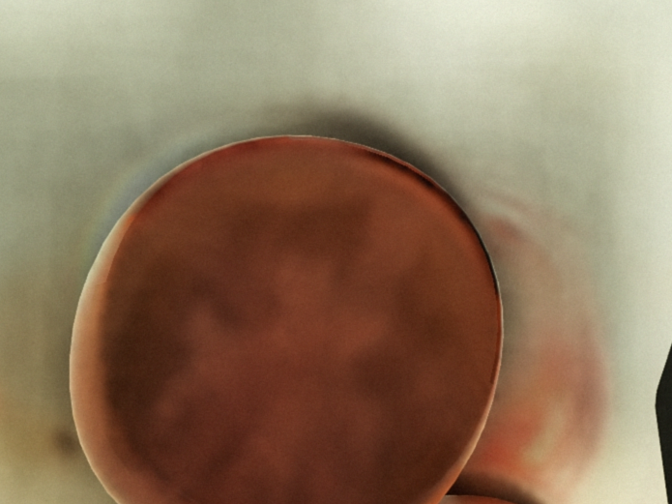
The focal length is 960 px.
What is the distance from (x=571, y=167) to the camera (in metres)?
0.166

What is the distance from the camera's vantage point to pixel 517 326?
0.168 metres

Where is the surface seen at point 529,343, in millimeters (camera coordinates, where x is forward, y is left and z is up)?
(168, -34, -16)

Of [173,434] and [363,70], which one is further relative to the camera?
[363,70]

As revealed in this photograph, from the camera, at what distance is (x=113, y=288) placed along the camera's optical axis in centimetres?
13.0

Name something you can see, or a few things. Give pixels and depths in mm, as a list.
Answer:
- red cut tomato (343,391): 134 mm

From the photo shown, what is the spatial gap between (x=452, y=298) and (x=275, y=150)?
1.32 inches

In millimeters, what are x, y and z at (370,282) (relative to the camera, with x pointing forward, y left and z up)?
(137, -5, -4)

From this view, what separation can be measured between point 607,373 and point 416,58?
6.5 centimetres

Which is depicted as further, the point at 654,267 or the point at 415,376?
the point at 654,267

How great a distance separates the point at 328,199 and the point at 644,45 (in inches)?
2.64

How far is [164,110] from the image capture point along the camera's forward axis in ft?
0.552

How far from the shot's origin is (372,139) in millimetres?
167

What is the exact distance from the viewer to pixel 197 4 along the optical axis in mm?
167

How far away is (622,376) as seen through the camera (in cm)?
16.7

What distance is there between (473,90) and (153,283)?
6.8 centimetres

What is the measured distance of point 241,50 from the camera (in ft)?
0.549
